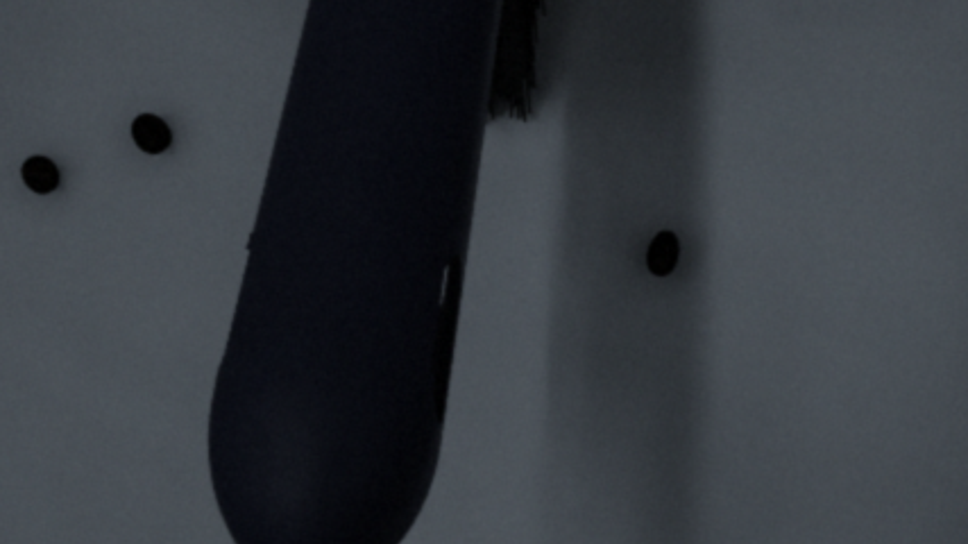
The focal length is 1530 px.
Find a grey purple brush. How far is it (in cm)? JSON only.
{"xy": [309, 307], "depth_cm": 19.2}
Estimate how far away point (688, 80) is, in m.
0.366
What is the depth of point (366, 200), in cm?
20.1
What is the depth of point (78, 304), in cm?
34.8
